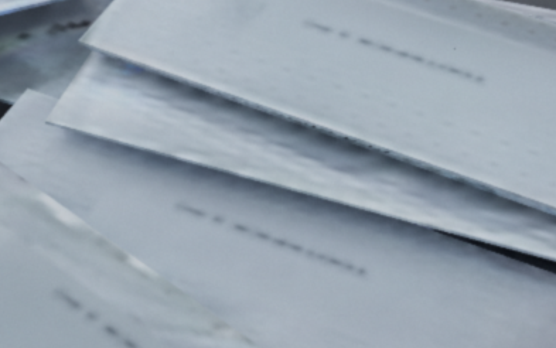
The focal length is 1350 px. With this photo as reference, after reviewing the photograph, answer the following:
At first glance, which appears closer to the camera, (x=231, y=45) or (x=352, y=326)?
(x=352, y=326)

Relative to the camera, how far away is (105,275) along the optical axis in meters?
0.18

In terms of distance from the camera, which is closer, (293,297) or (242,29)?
(293,297)

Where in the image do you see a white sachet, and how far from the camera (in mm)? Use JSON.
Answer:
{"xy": [388, 82], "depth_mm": 189}

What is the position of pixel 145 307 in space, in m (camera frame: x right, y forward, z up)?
(-0.017, 0.172, -0.017)

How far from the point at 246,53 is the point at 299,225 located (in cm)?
2.7

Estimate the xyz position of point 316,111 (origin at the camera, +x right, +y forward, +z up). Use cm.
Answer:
(0.5, 18.6, 0.9)

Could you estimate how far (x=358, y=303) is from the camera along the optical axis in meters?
0.18

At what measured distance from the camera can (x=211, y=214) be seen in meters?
0.19

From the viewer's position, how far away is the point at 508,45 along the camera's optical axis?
19.4 centimetres

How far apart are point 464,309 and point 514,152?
0.02 m

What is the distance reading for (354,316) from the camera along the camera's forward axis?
174 millimetres

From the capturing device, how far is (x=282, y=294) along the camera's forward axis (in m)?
0.18

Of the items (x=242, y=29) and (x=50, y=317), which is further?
(x=242, y=29)

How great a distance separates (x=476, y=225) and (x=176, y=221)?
1.60 inches

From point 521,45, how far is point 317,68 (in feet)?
0.10

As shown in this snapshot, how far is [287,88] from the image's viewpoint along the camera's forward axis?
0.621 feet

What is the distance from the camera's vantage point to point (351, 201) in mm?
182
